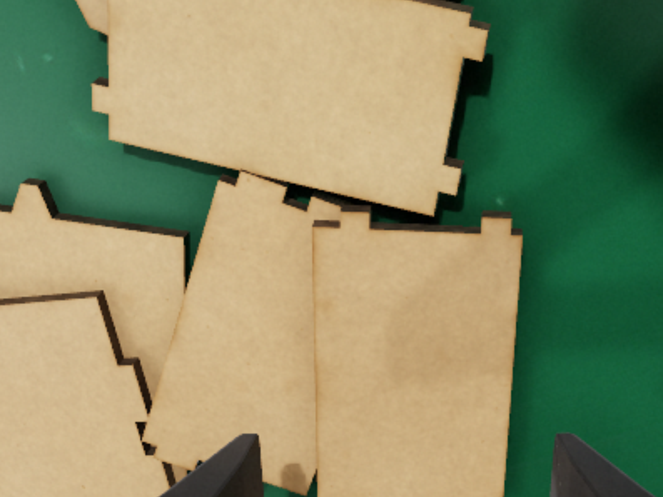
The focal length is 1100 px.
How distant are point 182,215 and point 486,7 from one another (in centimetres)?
6.2

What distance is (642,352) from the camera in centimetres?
17.8

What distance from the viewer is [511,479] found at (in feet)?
0.633

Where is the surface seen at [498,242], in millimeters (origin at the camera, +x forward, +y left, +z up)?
(171, -26, 1)

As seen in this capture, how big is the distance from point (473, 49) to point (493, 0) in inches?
0.42

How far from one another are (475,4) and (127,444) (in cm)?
10.0

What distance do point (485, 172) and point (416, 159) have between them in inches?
0.49

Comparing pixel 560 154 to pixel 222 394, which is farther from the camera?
pixel 222 394

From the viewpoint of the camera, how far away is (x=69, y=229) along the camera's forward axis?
18.9 centimetres

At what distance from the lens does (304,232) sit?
0.178m

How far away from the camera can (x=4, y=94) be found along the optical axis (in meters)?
0.186

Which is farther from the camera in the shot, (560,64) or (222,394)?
(222,394)

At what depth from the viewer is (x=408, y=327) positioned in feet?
0.587

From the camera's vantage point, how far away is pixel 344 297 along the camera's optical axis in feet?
0.584

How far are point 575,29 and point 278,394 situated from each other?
0.079 metres

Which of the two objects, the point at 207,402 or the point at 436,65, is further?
the point at 207,402

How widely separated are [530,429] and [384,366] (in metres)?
0.029

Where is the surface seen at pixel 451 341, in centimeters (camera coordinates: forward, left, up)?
(17.9, -2.0, -1.5)

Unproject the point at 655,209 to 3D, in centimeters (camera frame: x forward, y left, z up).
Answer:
(16.8, -5.0, 0.6)

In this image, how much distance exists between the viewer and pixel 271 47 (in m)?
0.164

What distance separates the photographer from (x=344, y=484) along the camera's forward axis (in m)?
0.194
